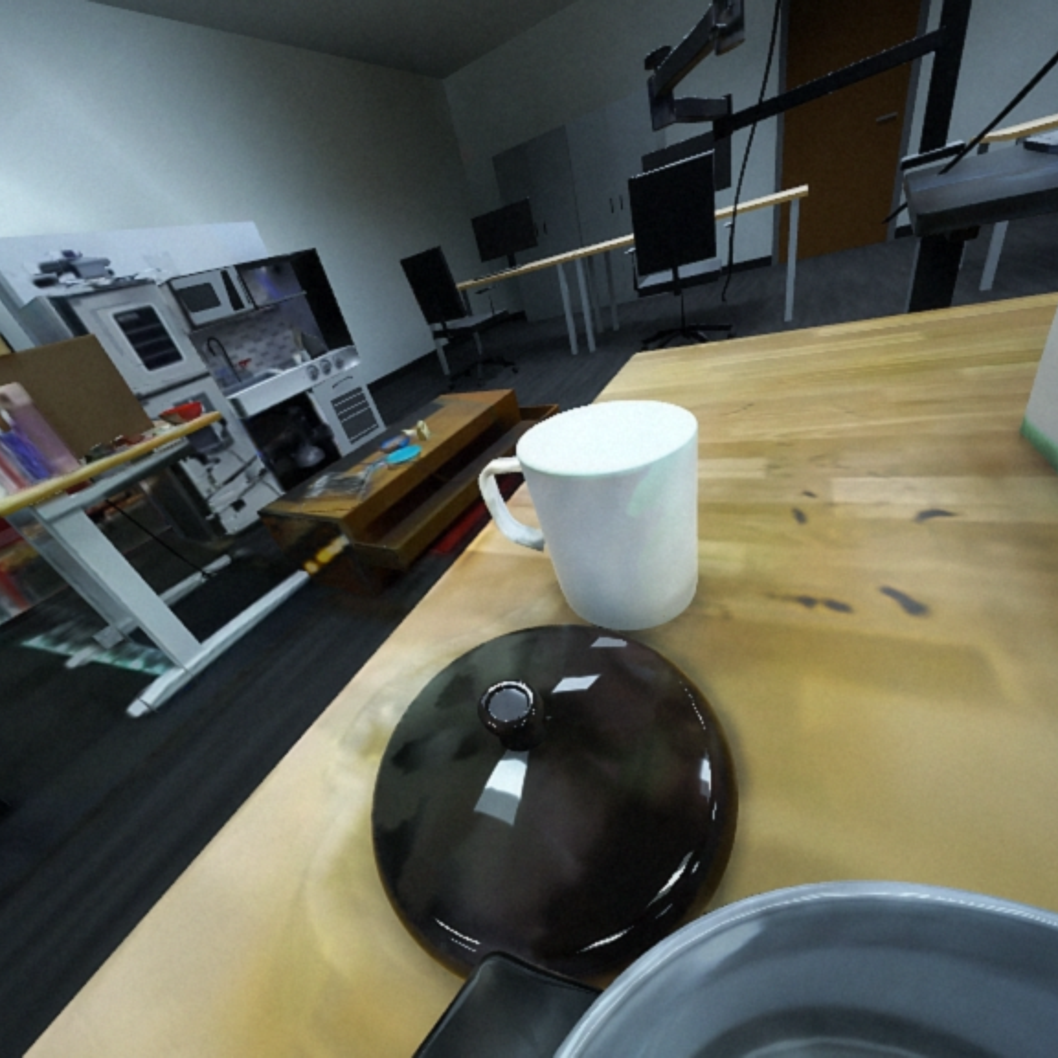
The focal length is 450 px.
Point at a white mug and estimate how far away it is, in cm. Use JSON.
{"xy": [610, 493], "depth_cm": 16.1}
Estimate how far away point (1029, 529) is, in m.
0.192
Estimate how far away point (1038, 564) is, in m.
0.177
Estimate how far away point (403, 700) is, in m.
0.202
